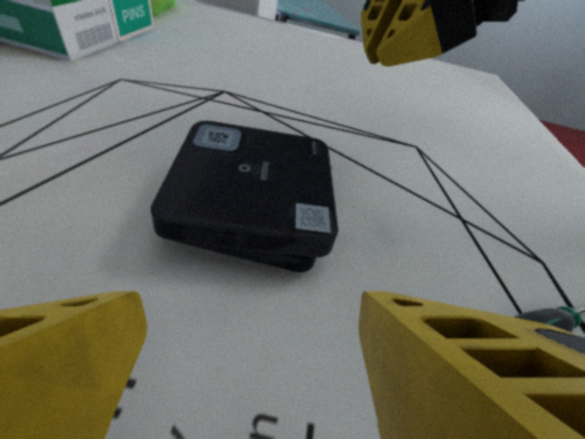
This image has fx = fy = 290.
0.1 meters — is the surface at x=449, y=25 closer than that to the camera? no
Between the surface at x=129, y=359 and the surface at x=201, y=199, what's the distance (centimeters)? About 11.2 centimeters, straight-line.
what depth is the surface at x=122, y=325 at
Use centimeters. Depth: 6.9 centimeters.
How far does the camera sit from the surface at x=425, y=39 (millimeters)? Somewhere near 197 millimeters.
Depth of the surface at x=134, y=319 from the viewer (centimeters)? Depth: 7.3 centimeters.
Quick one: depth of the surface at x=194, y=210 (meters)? Somewhere near 0.166 meters.
